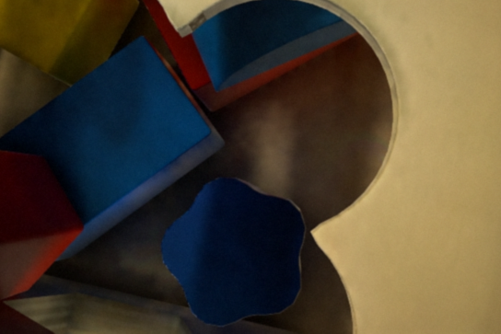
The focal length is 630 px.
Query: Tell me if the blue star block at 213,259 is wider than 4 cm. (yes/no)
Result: no
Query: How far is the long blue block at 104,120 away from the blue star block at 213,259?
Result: around 4.1 cm
